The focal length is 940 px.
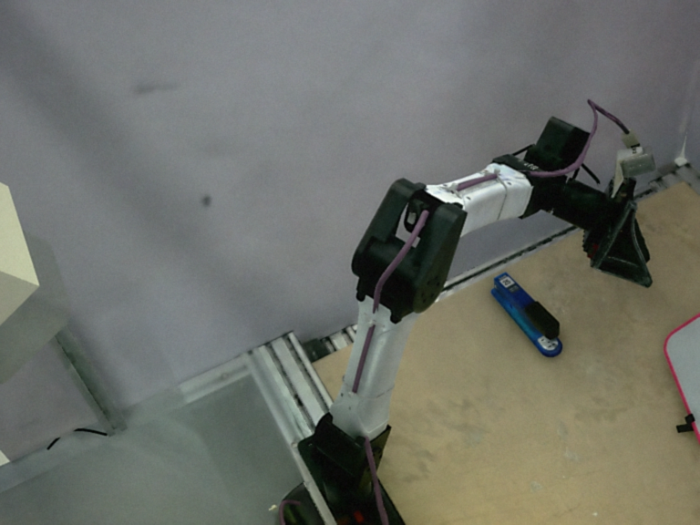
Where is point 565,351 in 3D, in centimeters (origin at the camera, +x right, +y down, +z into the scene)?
(32.2, 13.3, 140.5)

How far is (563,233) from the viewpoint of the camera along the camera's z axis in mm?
1574

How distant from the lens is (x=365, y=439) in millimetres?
1146

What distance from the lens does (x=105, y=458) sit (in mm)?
1372

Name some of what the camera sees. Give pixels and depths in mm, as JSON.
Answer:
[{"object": "blue stapler", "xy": [540, 334], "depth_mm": 1416}]

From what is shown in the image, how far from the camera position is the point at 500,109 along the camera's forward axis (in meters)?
1.34

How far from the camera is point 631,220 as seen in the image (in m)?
1.20

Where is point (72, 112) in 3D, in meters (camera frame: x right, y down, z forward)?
(-0.300, -0.162, 1.017)

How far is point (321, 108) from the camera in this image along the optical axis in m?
1.18

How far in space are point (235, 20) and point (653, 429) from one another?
0.79 m

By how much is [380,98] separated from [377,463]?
1.532ft

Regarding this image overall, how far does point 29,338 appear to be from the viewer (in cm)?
32.2

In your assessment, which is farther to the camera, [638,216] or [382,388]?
[638,216]

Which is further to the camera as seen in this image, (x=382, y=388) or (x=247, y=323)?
(x=247, y=323)

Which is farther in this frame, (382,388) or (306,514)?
(306,514)

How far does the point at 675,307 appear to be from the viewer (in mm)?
1430

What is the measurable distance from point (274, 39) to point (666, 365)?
74.4 centimetres

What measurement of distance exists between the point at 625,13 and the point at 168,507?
0.94 metres
